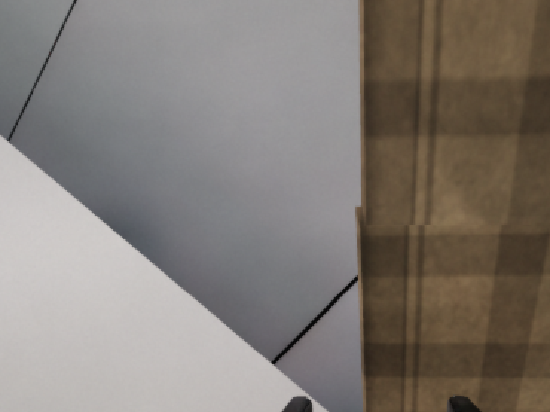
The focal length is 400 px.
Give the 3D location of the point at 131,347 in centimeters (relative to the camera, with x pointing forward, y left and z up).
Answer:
(27.3, 9.2, -9.5)

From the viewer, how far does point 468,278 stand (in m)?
0.11

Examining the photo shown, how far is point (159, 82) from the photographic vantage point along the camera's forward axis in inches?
18.50

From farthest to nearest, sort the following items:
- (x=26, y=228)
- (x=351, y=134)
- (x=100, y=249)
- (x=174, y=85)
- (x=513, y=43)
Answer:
(x=174, y=85), (x=351, y=134), (x=100, y=249), (x=26, y=228), (x=513, y=43)

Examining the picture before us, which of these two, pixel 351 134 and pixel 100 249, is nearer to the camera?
pixel 100 249

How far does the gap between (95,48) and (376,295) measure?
45.8 cm

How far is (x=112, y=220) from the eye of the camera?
20.85 inches

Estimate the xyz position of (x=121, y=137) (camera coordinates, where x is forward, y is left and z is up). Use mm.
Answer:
(498, 164, 71)

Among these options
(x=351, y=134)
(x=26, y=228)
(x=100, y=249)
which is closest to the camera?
(x=26, y=228)

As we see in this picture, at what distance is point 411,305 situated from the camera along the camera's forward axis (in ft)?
0.38

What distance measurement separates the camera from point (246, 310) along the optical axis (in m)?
0.51

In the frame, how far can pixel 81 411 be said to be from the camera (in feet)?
0.73

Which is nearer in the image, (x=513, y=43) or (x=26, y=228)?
(x=513, y=43)

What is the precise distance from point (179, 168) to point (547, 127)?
0.43 m

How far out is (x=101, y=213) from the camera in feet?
1.74

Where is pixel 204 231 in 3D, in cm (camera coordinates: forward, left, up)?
(49.9, 7.9, -3.4)

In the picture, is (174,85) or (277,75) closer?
(277,75)

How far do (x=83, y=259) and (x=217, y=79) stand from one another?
0.760 ft

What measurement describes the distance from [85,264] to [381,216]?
262 millimetres

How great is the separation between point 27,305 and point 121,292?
0.06 m

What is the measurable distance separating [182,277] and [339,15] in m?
0.35

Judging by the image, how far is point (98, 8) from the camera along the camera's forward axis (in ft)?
1.54

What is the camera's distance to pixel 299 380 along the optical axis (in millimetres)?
506
